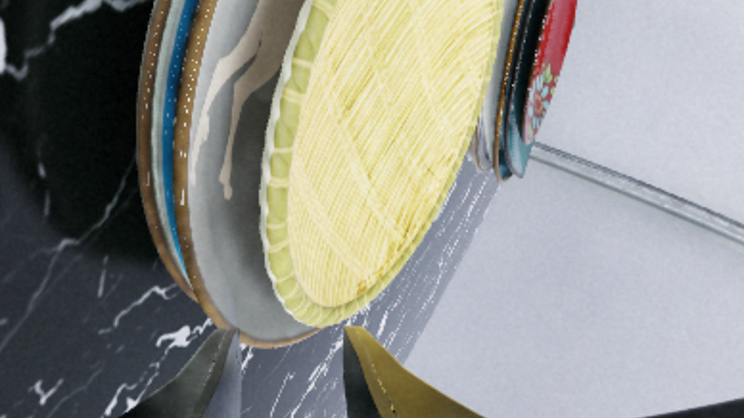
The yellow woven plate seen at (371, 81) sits 4.1 in from the gripper's fingertips.
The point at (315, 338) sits 9.5 in from the gripper's fingertips.
